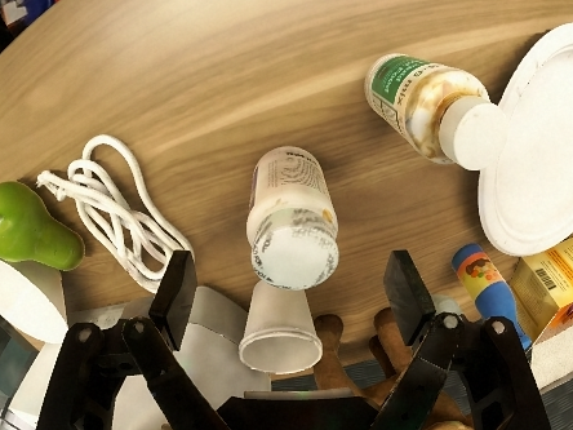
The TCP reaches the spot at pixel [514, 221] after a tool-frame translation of 213mm to the right, 49mm down and 73mm forward.
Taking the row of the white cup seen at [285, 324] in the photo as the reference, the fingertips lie above it.
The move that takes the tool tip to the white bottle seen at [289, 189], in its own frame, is 0mm to the left, 20mm up and 18mm forward.
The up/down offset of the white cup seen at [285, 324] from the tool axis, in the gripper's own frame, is 89mm down.
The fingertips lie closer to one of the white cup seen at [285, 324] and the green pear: the white cup.
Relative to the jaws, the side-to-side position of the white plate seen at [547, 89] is 210mm to the right.
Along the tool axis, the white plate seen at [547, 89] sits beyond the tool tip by 78mm.
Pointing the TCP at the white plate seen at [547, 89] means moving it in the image up.
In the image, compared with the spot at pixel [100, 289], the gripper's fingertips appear higher.
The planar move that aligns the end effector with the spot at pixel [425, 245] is 120mm to the right and 71mm down.
